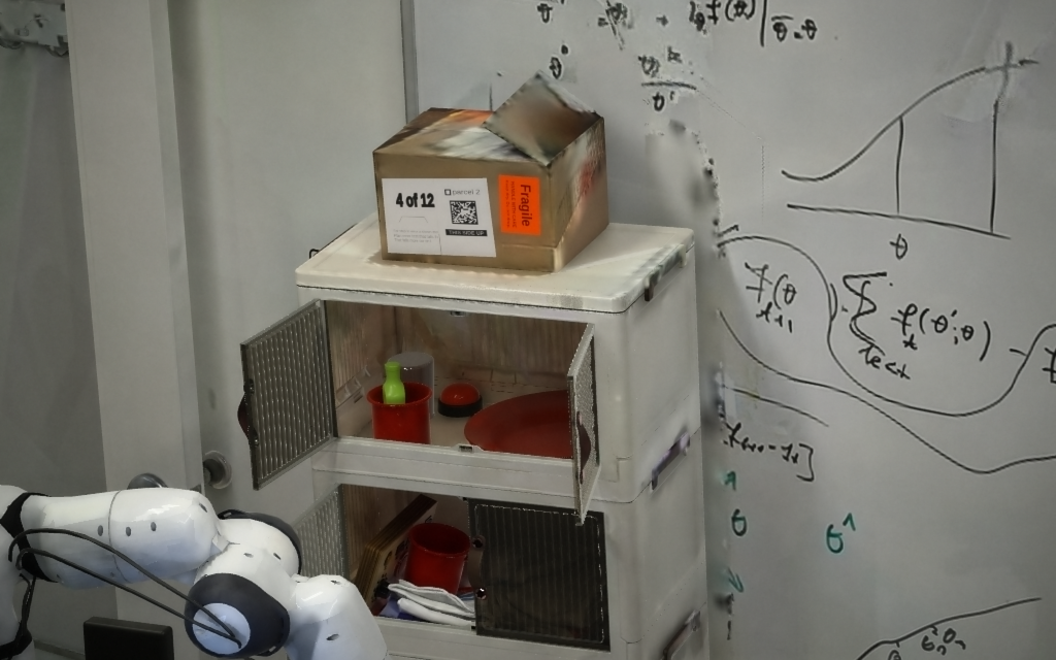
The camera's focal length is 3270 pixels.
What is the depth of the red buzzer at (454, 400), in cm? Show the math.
Actual size ≈ 6.4 cm
Opposite edges: (437, 400), (482, 400)
Size in the image = 482 - 437 = 45 px
Depth = focal length × actual size / size in the image = 3270 × 6.4 / 45 = 465.1 cm
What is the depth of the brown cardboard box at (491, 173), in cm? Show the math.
Actual size ≈ 32.1 cm
Opposite edges: (374, 179), (606, 168)
Size in the image = √((606 - 374)² + (179 - 168)²) = 232 px
Depth = focal length × actual size / size in the image = 3270 × 32.1 / 232 = 452.4 cm
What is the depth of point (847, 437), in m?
4.46
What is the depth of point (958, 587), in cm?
442.4
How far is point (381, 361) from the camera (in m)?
4.65
